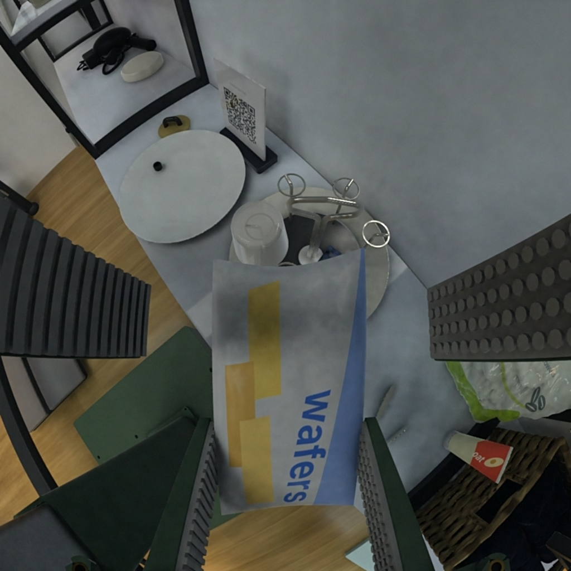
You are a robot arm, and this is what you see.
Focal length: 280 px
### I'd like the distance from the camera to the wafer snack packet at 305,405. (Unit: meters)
Depth: 0.10 meters.

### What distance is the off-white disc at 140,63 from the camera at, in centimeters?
Close to 61 centimeters.

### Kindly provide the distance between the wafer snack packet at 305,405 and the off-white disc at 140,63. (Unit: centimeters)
Around 102 centimeters.

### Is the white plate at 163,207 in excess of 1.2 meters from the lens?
No

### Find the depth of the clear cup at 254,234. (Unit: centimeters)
I'd estimate 34 centimeters.

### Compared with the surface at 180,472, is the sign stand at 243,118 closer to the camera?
No

